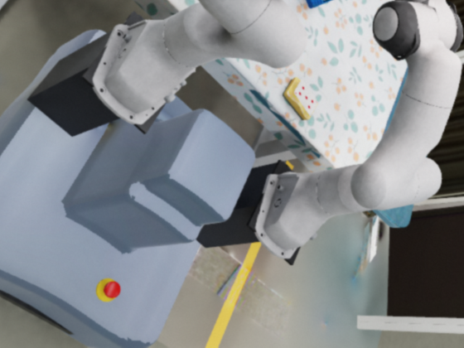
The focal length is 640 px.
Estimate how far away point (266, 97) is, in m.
1.627
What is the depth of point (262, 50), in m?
1.158
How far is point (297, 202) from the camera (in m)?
1.519
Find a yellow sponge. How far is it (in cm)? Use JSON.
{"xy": [290, 87], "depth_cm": 166.5}
